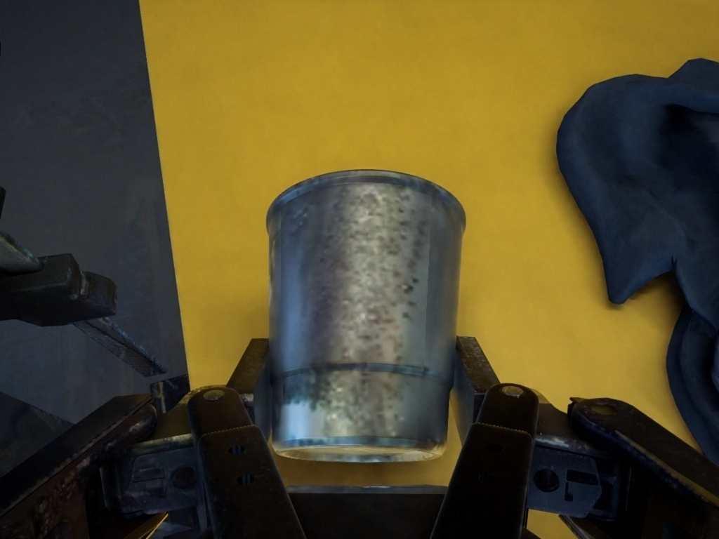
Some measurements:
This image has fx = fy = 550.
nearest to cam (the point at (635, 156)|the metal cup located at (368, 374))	the metal cup located at (368, 374)
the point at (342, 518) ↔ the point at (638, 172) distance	20 centimetres
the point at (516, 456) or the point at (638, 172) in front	the point at (516, 456)
